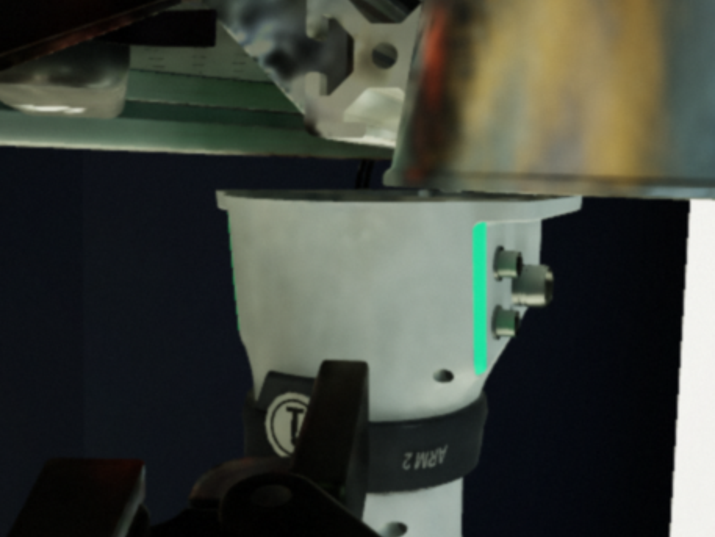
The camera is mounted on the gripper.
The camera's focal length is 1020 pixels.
Point (282, 209) is at a depth of 46.5 cm.
Measured from the camera, point (421, 309) is 47.0 cm away.
The range from the camera to point (409, 387) is 47.8 cm.
